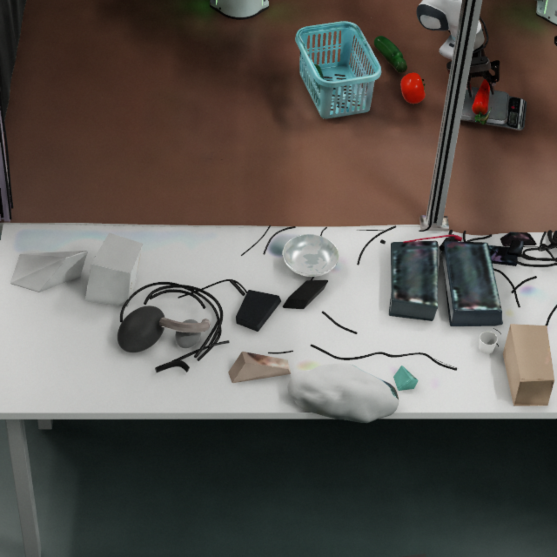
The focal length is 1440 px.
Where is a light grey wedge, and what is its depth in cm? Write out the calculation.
Pixel: (58, 268)
Edges: (13, 273), (81, 270)
Apparent size = √((81 − 13)² + (273 − 270)²) = 68 px
Actual size ≈ 17.8 cm
Depth = focal length × actual size / apparent size = 1440 × 17.8 / 68 = 376.9 cm
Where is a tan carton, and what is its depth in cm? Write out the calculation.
Pixel: (536, 376)
Edges: (522, 324), (534, 405)
Apparent size = √((534 − 522)² + (405 − 324)²) = 82 px
Actual size ≈ 20.2 cm
Depth = focal length × actual size / apparent size = 1440 × 20.2 / 82 = 354.7 cm
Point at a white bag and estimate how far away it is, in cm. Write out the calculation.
Pixel: (333, 398)
Edges: (288, 383), (398, 399)
Apparent size = √((398 − 288)² + (399 − 383)²) = 111 px
Actual size ≈ 26.7 cm
Depth = focal length × actual size / apparent size = 1440 × 26.7 / 111 = 346.4 cm
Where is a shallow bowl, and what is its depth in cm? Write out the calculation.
Pixel: (309, 249)
Edges: (283, 255), (339, 255)
Apparent size = 339 − 283 = 56 px
Actual size ≈ 14.8 cm
Depth = focal length × actual size / apparent size = 1440 × 14.8 / 56 = 380.6 cm
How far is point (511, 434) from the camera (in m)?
4.352
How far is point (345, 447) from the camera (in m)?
4.290
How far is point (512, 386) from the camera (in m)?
3.518
